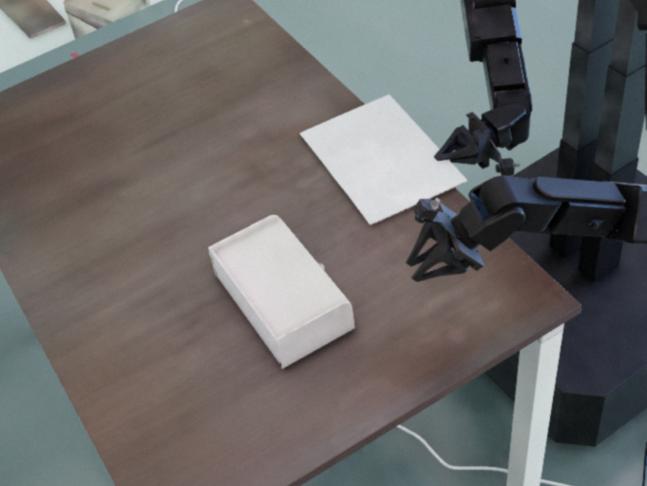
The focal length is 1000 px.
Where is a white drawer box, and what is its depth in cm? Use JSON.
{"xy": [300, 297], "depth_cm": 166.9}
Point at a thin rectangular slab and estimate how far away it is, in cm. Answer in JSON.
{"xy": [358, 154], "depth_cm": 197.3}
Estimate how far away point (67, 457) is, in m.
2.459
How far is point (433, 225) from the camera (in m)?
1.516
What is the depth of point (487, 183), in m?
1.481
